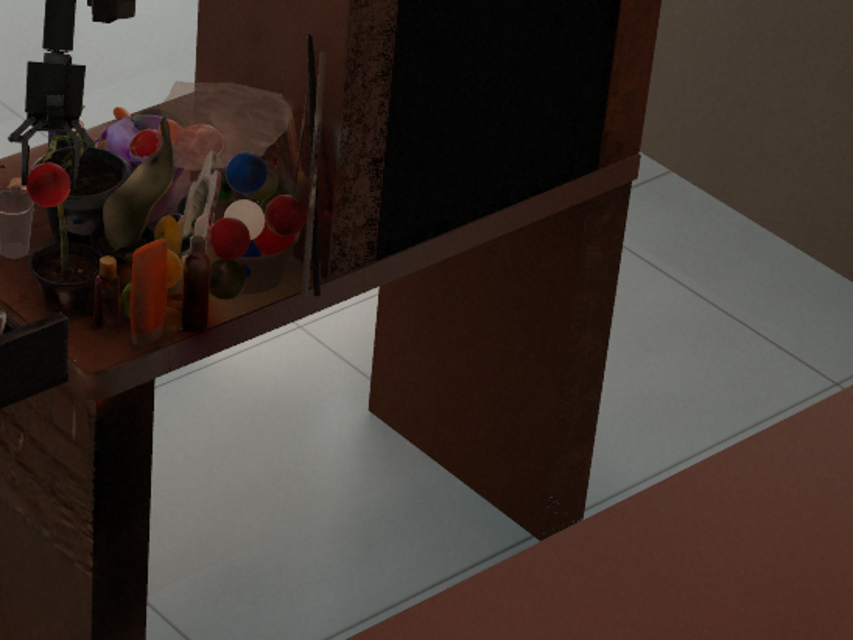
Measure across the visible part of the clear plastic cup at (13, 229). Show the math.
Real span ≈ 11.9 cm
Edges: (13, 188), (13, 258)
Span in pixels = 258 - 188 = 70 px
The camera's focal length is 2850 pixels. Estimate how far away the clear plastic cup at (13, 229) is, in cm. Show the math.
Depth = focal length × real span / span in pixels = 2850 × 11.9 / 70 = 484.5 cm
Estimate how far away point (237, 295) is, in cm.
470.2
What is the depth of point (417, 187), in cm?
487.3
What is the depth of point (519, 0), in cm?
486.4
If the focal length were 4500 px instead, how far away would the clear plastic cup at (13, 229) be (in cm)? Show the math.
Depth = focal length × real span / span in pixels = 4500 × 11.9 / 70 = 765.0 cm
